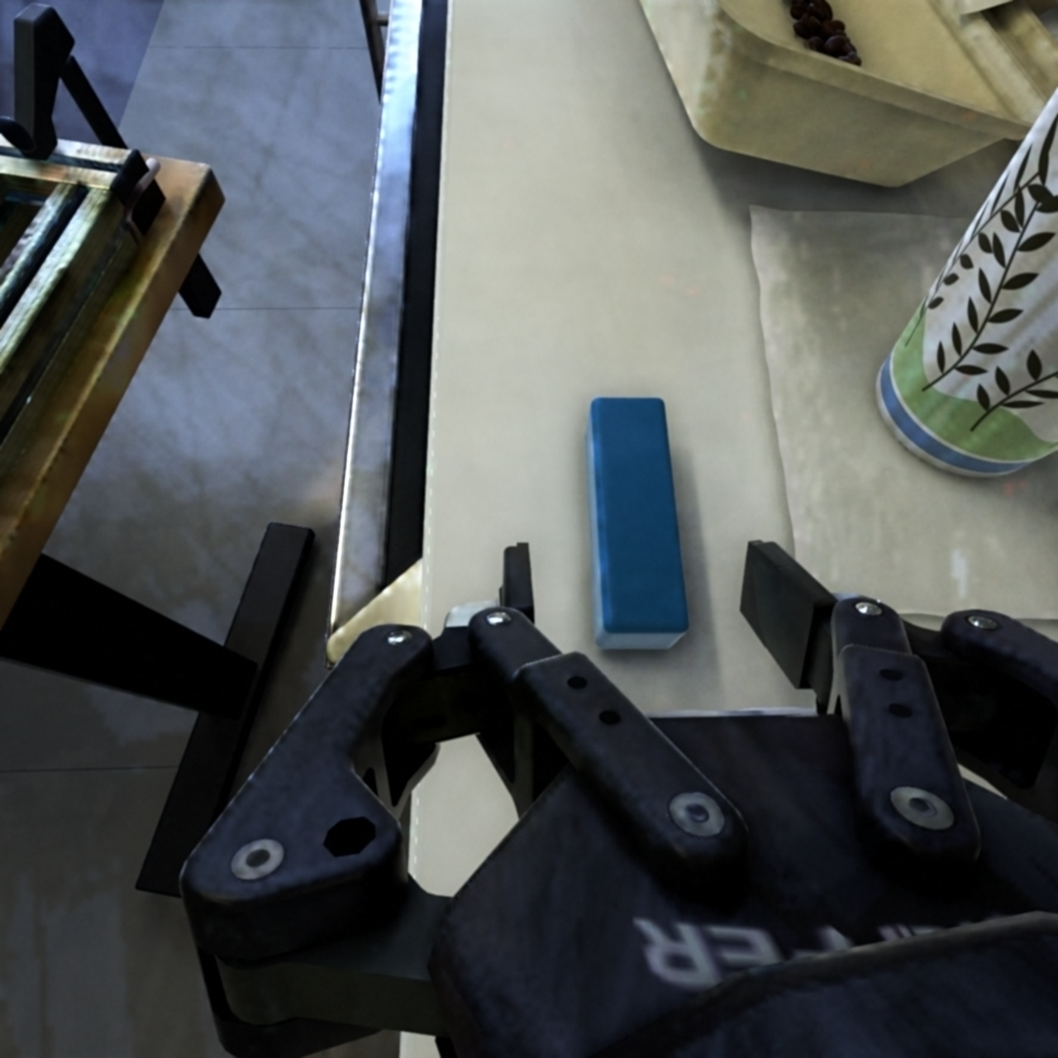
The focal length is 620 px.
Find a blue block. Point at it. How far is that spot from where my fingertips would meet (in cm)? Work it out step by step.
Where the fingertips would meet: at (633, 571), depth ≈ 17.0 cm
Blue block: at (620, 451), depth ≈ 19.1 cm
Forward = object depth - fingertip depth = 19.1 - 17.0 = 2.1 cm
Right of the fingertips ≈ 0.0 cm
Down from the fingertips ≈ -3.5 cm
Total distance = √(forward² + right² + down²) = √(2.1² + 0.0² + (-3.5)²) = 4.1 cm
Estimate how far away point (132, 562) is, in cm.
110.6
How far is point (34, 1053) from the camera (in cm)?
82.9
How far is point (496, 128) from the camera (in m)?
0.286
